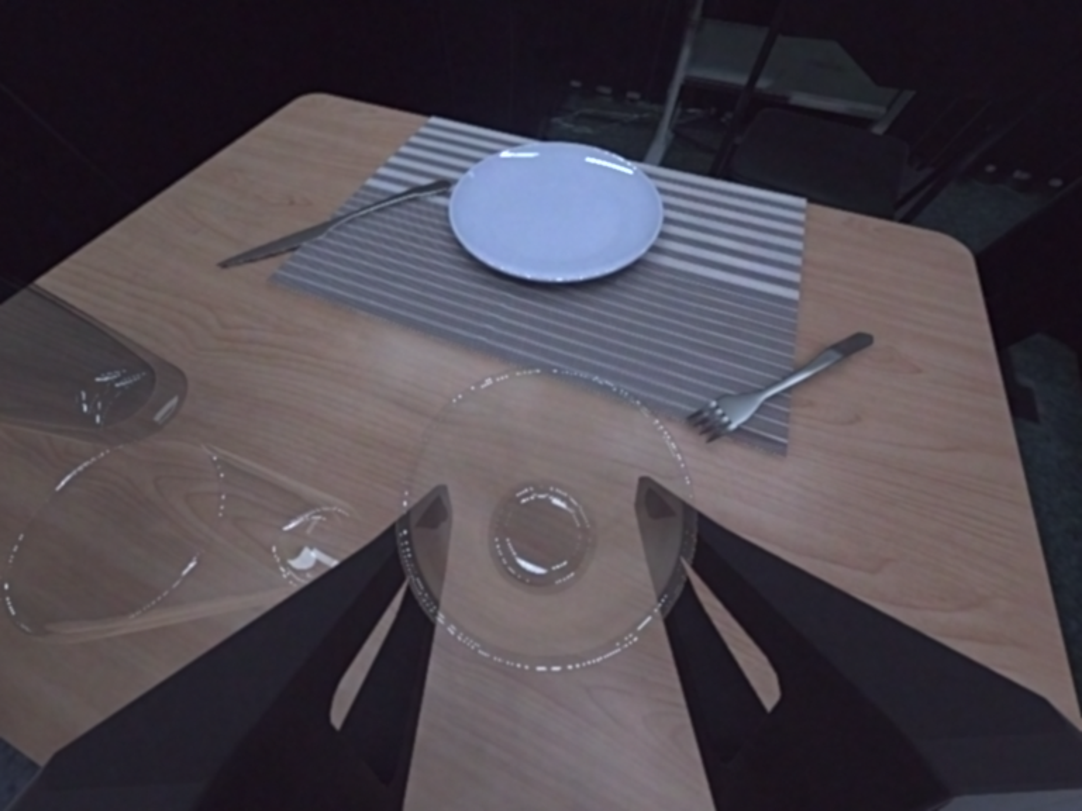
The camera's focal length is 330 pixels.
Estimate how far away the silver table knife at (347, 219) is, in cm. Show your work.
True size ≈ 22.4 cm
Opposite edges: (229, 264), (449, 181)
Size in the image = sqrt((449 - 229)^2 + (264 - 181)^2) = 235 px
Distance = focal length * true size / size in the image = 330 * 22.4 / 235 = 31.5 cm
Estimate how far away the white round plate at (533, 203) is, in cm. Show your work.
True size ≈ 20.3 cm
Opposite edges: (449, 212), (663, 212)
Size in the image = 663 - 449 = 214 px
Distance = focal length * true size / size in the image = 330 * 20.3 / 214 = 31.3 cm
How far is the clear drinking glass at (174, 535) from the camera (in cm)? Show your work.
True size ≈ 6.6 cm
Opposite edges: (154, 435), (192, 619)
Size in the image = sqrt((192 - 154)^2 + (619 - 435)^2) = 188 px
Distance = focal length * true size / size in the image = 330 * 6.6 / 188 = 11.6 cm
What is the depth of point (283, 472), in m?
0.227
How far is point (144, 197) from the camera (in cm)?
106.9
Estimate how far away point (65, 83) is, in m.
0.879
